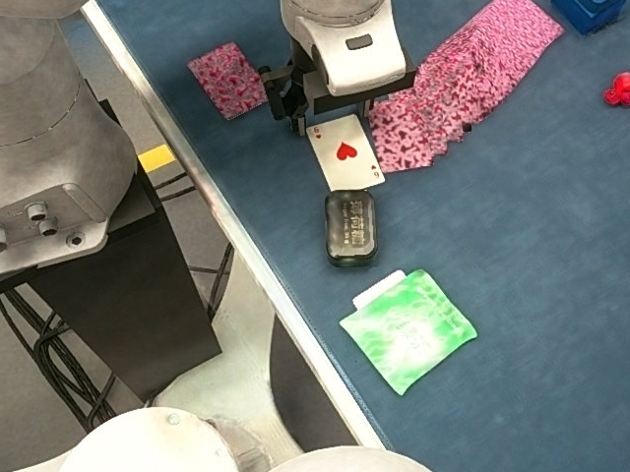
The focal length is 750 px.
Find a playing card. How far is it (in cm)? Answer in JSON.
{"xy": [348, 146], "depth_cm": 78.2}
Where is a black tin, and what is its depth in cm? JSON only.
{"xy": [353, 247], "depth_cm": 70.5}
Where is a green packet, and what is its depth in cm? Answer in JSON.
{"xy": [421, 334], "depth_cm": 69.4}
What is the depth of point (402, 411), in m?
0.666
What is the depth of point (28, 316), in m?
1.353
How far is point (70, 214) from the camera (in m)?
0.659
